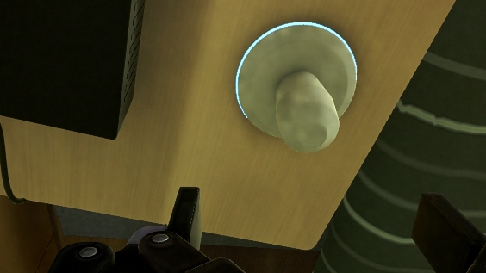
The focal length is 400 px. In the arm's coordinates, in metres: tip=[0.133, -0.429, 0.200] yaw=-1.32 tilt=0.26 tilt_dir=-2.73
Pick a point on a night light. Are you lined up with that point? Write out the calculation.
Night light: pixel (314, 91)
Going straight down, the gripper lands at: (258, 12)
Error right in the image ≈ 0.044 m
Error up in the image ≈ -0.038 m
Image right, in the arm's axes = (cos(yaw), sin(yaw)) = (cos(-1.32), sin(-1.32)) = (0.248, -0.969)
Image up, in the arm's axes = (-sin(yaw), cos(yaw)) = (0.969, 0.248)
Move = error right · image right + error up · image up = 0.044 · (0.248, -0.969) + (-0.038) · (0.969, 0.248) = (-0.026, -0.052) m
New position = tip + move = (0.133, -0.429) + (-0.026, -0.052) = (0.107, -0.481) m
Distance to move = √((-0.026)² + (-0.052)²) = 0.058 m
Lined up (within 0.02 m)? 0.058 ≥ 0.02, so no
